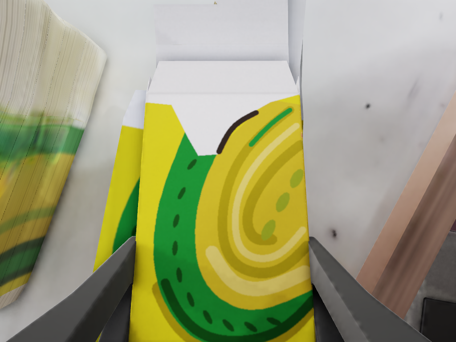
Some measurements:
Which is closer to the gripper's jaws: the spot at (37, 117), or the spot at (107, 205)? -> spot at (107, 205)
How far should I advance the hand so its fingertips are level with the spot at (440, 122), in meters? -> 0.131
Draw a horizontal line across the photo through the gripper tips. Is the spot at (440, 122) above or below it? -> above
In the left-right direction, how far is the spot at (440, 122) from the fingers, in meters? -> 0.149 right
